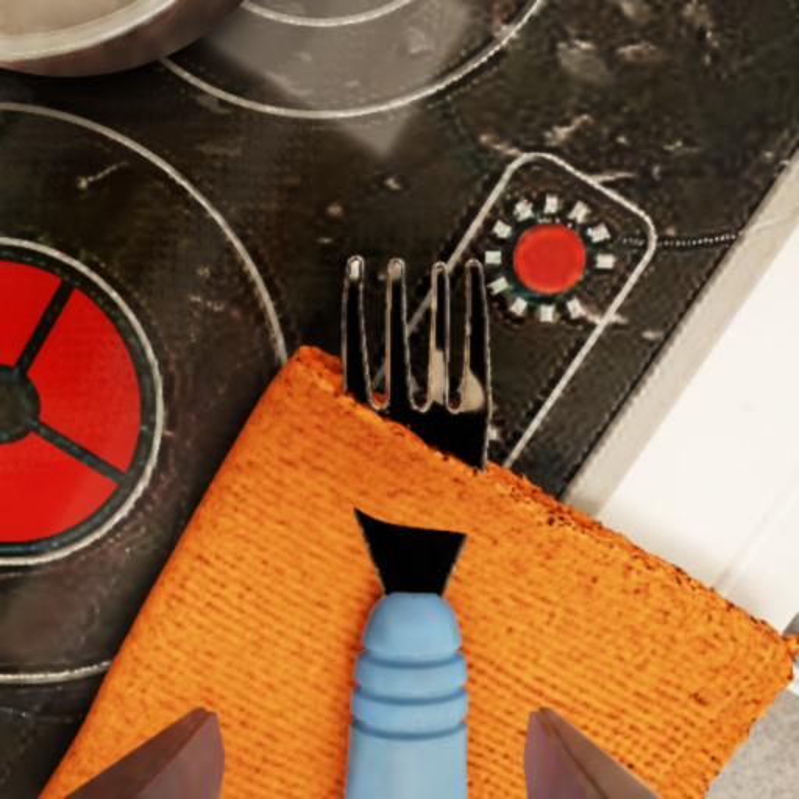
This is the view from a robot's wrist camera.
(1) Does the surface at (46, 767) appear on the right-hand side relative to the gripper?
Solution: Nope
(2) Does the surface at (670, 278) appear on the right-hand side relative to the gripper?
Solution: Yep
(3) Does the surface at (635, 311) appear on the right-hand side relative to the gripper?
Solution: Yep
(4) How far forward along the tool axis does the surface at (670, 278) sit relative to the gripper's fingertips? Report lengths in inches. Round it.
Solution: Roughly 3 inches ahead of the tips.
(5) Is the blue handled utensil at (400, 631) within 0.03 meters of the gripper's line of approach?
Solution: Yep
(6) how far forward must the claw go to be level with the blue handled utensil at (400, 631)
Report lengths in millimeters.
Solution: That'd be 28 millimeters.
